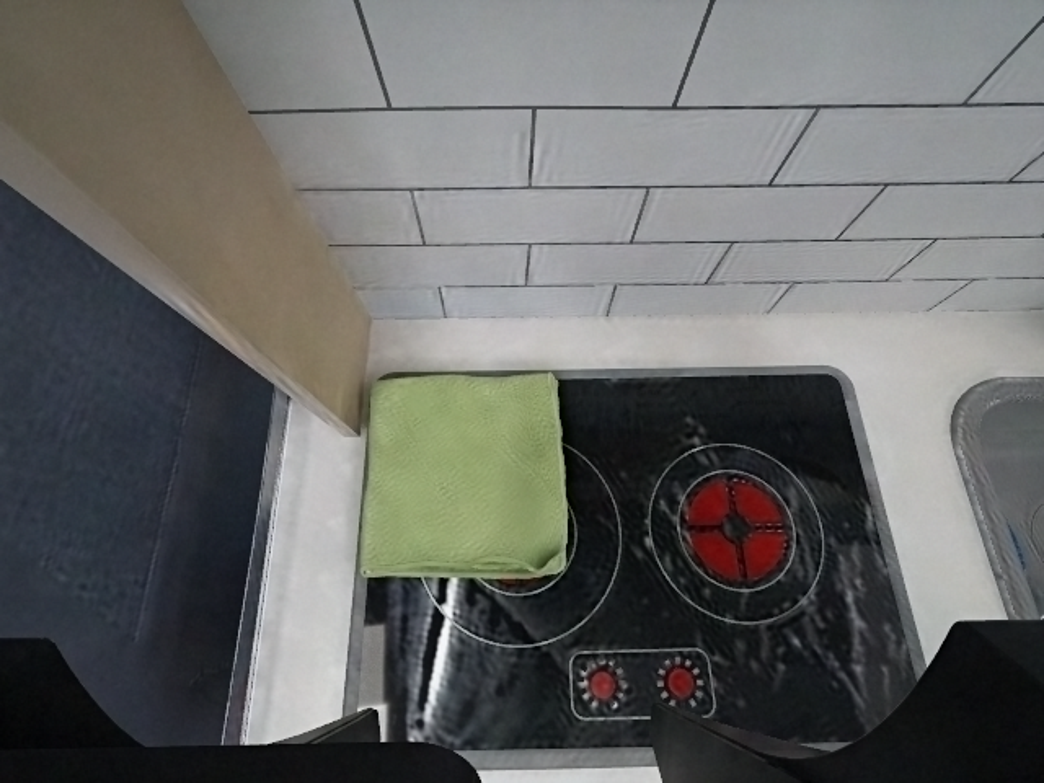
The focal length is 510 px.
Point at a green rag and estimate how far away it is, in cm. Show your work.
Position in the image: (460, 437)
Edges: (464, 375), (464, 577)
Size in pixels = 577 - 375 = 202 px
True size ≈ 10.6 cm
Depth = focal length · true size / size in pixels = 510 · 10.6 / 202 = 26.8 cm
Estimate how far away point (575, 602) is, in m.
0.25
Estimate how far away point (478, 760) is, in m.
0.23
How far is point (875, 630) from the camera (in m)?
0.25
